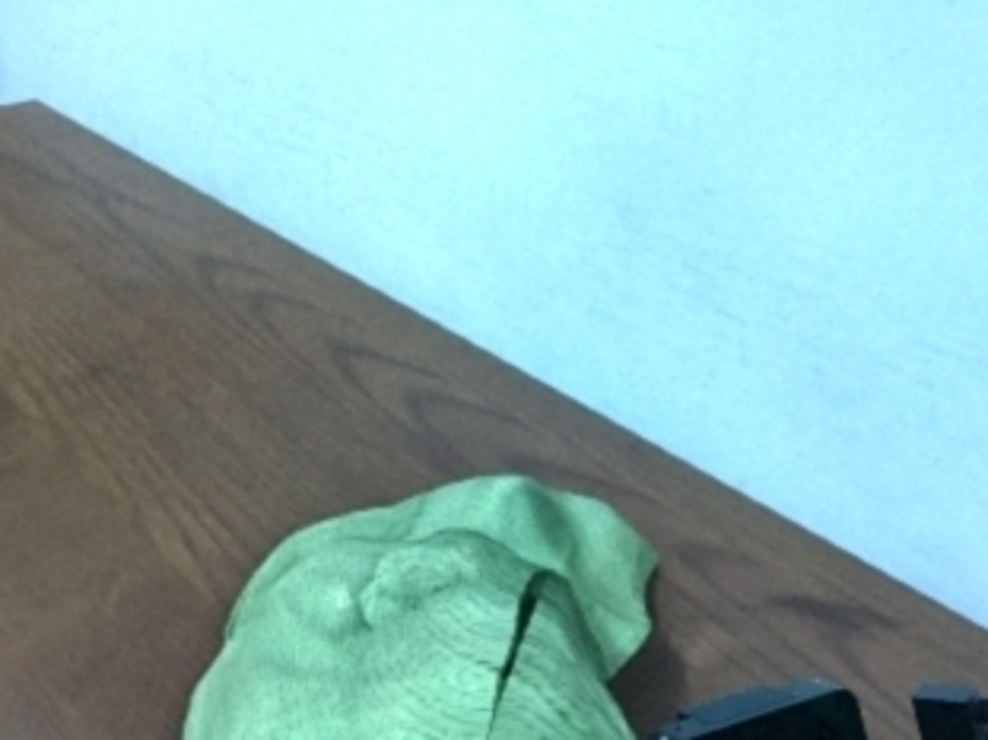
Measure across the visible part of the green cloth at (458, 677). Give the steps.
True size ≈ 22.5 cm
Opposite edges: (187, 709), (628, 658)
Size in pixels = √((628 − 187)² + (709 − 658)²) = 444 px
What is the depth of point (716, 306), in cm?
61.0
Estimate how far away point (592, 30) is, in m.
0.601
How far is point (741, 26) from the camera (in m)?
0.533
